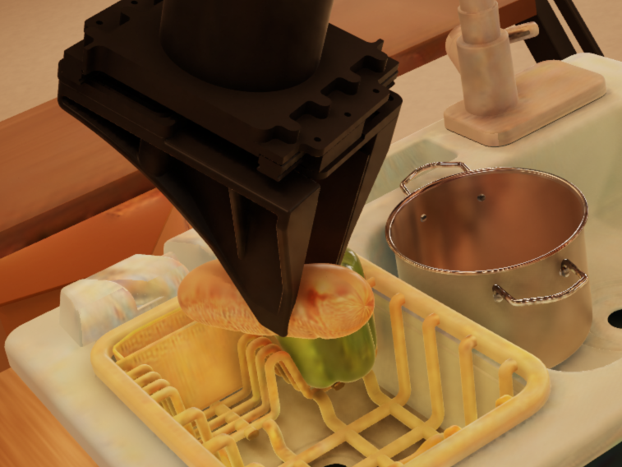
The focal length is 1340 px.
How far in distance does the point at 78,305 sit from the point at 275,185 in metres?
0.202

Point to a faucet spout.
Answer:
[465,42]

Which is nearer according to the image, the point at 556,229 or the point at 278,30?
the point at 278,30

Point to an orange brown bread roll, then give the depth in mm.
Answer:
(320, 307), 492 mm

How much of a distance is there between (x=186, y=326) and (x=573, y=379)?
0.586ft

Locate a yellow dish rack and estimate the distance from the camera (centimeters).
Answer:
(209,364), 61.7 centimeters

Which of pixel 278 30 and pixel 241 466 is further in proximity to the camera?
pixel 241 466

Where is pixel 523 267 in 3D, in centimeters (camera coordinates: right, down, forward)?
(9.5, 1.5, 59.7)

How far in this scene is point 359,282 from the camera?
495mm

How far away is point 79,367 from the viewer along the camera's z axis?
61.1 centimetres

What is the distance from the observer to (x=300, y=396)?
0.647 metres

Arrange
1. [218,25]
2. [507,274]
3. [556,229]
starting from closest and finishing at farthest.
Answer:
[218,25] < [507,274] < [556,229]

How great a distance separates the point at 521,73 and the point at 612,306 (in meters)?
0.162

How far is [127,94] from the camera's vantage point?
46.7 centimetres

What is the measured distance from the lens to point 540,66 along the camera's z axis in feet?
2.529

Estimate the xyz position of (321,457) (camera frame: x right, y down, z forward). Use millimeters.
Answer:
(5, 101, 606)

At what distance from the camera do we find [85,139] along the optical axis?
84.0 centimetres

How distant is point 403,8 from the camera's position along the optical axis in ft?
3.035

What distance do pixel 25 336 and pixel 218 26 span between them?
26.1cm

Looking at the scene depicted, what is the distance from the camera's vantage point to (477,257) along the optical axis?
699 mm
